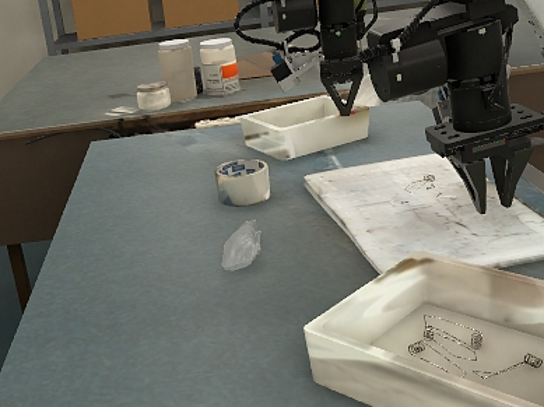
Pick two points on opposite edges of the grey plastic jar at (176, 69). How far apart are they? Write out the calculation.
True size: about 14.8 cm
Opposite edges: (173, 40), (181, 100)
Apparent size = sqrt((181 - 173)^2 + (100 - 40)^2) = 61 px
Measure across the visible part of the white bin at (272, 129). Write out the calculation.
True size: about 24.2 cm
Opposite edges: (244, 142), (369, 111)
Apparent size = sqrt((369 - 244)^2 + (142 - 111)^2) = 129 px
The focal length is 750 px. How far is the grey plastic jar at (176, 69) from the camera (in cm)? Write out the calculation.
Depth = focal length * true size / apparent size = 750 * 14.8 / 61 = 182.0 cm
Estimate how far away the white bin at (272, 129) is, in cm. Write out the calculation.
Depth = focal length * true size / apparent size = 750 * 24.2 / 129 = 140.7 cm
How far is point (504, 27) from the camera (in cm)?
73.1
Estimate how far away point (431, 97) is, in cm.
172.1
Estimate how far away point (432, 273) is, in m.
0.805
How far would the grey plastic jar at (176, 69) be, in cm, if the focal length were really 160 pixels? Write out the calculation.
Depth = focal length * true size / apparent size = 160 * 14.8 / 61 = 38.8 cm
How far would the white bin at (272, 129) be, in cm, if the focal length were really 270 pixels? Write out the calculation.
Depth = focal length * true size / apparent size = 270 * 24.2 / 129 = 50.7 cm
